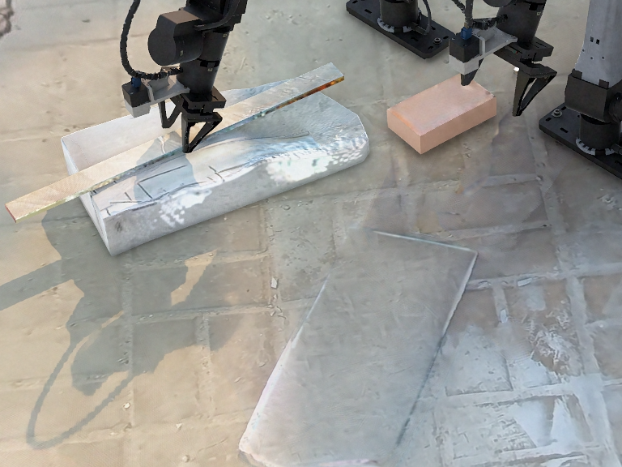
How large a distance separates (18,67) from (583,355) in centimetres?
111.7

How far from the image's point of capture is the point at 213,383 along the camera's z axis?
2796 mm

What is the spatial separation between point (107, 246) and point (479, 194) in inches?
22.33

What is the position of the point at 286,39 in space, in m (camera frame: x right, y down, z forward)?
(-0.041, -0.322, 3.326)

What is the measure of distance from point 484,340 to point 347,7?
2.538ft

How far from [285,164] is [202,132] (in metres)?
0.138

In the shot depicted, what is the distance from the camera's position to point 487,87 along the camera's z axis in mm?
3201

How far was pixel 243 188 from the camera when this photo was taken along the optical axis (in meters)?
3.027

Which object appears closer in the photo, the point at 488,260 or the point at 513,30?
the point at 513,30

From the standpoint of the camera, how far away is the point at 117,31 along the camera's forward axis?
11.081 ft

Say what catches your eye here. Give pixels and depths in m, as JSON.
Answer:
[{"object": "orange brick", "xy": [425, 112], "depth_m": 3.091}, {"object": "white block", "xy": [221, 183], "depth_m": 2.997}, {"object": "long beige strip", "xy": [113, 173], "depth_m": 2.992}]

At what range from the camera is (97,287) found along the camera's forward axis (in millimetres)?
2948

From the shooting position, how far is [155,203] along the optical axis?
296.7 centimetres

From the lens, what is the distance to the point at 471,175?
3058mm

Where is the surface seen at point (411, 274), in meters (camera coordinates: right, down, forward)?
(0.147, 0.060, 2.918)

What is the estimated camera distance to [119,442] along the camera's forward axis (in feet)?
8.969

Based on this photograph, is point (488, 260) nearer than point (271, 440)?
No

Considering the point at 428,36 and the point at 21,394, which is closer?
the point at 21,394
